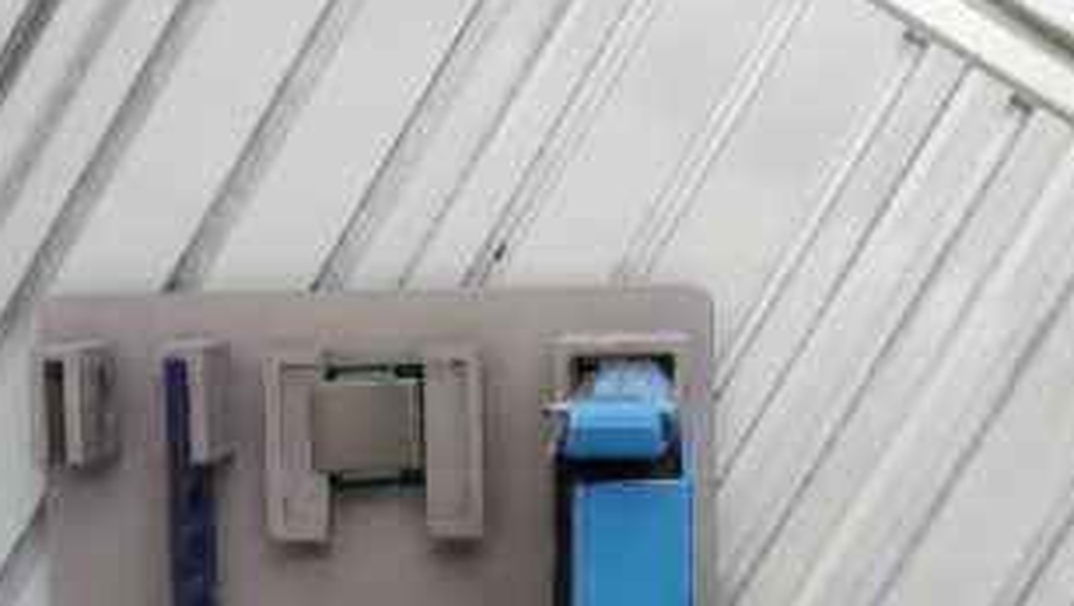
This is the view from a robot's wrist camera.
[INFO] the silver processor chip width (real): 0.034 m
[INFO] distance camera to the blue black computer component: 0.204 m
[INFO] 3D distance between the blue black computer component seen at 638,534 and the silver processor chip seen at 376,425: 0.159 m
